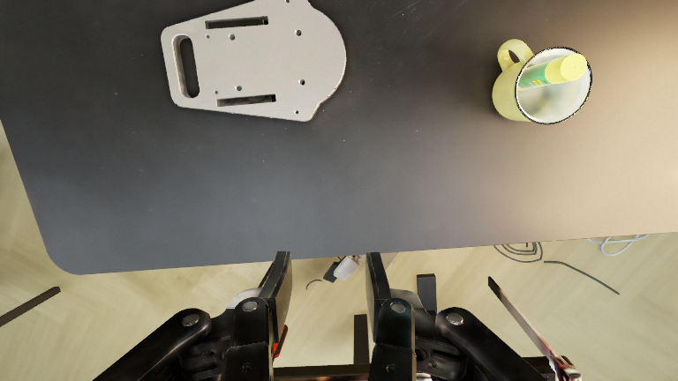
Please report the left/right offset of the point at (327, 25) from the gripper. Reply in plain English.
It's 1.3 cm to the left.

Please report the left/right offset of the point at (419, 42) from the gripper. Reply in plain English.
It's 13.0 cm to the right.

Please report the left/right offset of the point at (233, 82) from the gripper. Reply in plain English.
It's 16.1 cm to the left.

Estimate depth: the point at (233, 82). Reply in plain English.
About 47.3 cm from the camera.

